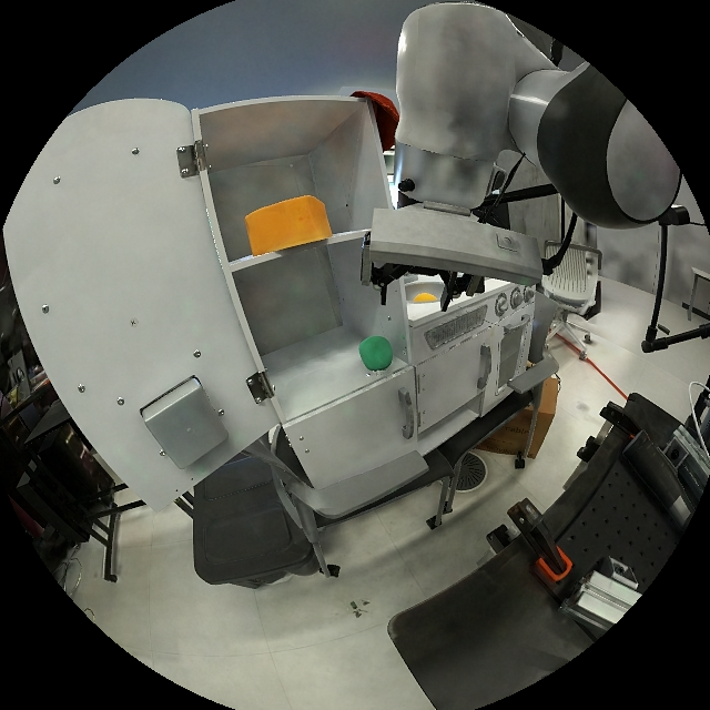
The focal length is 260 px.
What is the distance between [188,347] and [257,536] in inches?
28.42

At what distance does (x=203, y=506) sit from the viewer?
753 mm

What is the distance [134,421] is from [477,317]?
0.615 meters

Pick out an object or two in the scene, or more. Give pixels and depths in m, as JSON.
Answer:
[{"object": "green ball", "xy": [375, 350], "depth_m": 0.438}, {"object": "fridge door", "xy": [143, 254], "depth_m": 0.197}, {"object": "cabinet door", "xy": [452, 371], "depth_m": 0.525}, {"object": "orange block", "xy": [272, 220], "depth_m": 0.274}]

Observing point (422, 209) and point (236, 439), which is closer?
point (422, 209)

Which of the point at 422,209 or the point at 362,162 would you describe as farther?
the point at 362,162

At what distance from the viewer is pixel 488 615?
0.434 feet

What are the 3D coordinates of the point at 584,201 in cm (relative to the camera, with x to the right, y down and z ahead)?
(12.4, -8.3, 8.2)

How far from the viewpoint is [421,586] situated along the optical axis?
632mm

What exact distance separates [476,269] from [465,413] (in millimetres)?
639

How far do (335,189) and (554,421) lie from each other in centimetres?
151.1

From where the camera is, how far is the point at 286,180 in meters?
0.484

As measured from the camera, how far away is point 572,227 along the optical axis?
4.73 inches

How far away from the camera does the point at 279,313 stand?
59.9cm

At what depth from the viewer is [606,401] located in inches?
42.22

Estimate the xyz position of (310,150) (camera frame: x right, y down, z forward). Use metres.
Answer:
(-0.101, -0.461, 0.448)

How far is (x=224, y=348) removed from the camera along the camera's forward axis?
299mm

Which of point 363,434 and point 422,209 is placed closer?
point 422,209
